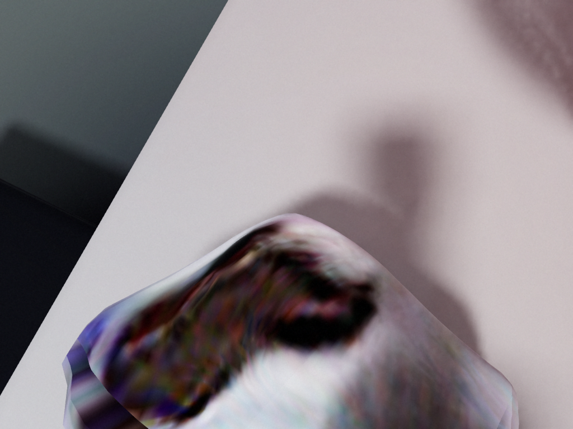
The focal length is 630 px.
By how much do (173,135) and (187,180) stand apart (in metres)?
0.034

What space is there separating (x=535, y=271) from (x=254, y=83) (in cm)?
20.2

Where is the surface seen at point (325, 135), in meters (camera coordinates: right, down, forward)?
(0.023, -0.047, 0.377)

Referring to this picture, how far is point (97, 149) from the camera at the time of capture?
95.8 centimetres

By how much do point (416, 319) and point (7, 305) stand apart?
42.0 cm

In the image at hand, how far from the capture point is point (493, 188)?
34.1cm

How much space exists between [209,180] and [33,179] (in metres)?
0.673

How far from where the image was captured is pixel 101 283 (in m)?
0.379

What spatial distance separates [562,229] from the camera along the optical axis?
325mm

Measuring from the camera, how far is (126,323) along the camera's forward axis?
0.192m

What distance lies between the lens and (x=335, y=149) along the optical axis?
0.372 metres

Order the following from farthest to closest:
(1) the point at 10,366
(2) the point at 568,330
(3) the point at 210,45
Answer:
(1) the point at 10,366 → (3) the point at 210,45 → (2) the point at 568,330

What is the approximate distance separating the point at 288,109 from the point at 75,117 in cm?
68.9

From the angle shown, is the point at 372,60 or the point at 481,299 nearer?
the point at 481,299

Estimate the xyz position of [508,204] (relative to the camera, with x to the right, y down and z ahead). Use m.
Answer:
(0.118, -0.005, 0.336)

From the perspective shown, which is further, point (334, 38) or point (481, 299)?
point (334, 38)

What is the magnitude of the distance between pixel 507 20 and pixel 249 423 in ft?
0.982

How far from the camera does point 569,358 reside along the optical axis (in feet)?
0.997

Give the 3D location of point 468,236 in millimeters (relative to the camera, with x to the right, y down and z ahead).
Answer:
(96, 12, 336)

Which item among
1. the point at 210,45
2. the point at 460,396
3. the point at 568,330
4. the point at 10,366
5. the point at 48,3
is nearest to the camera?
the point at 460,396

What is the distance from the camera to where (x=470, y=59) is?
0.371 metres

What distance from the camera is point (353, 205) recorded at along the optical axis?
35.7 centimetres

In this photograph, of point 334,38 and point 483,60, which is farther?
point 334,38
